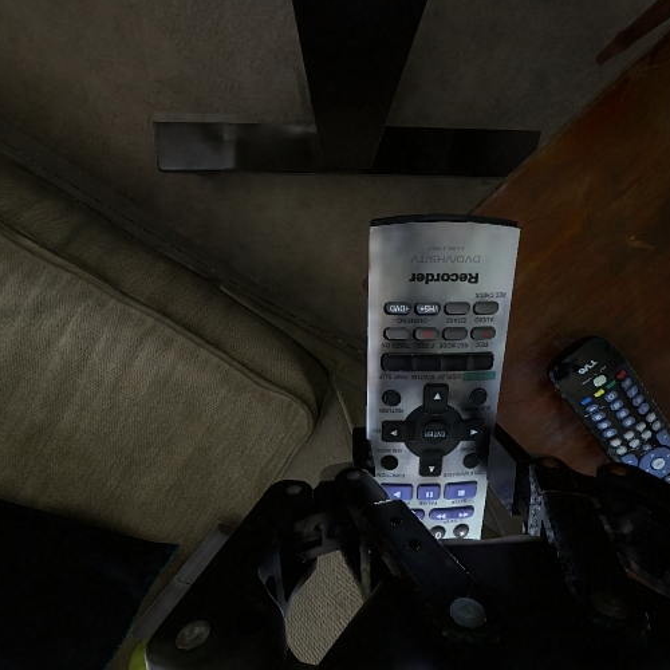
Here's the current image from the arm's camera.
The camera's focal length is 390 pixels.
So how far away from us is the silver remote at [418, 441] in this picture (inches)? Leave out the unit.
5.7
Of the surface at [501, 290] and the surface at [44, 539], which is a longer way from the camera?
surface at [44, 539]
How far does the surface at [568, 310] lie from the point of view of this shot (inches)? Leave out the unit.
10.8
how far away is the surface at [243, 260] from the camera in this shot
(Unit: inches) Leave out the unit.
32.9
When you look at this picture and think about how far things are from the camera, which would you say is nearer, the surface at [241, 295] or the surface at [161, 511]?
surface at [161, 511]
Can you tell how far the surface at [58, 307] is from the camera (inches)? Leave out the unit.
16.4
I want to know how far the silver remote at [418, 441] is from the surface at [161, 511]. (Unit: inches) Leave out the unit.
16.9
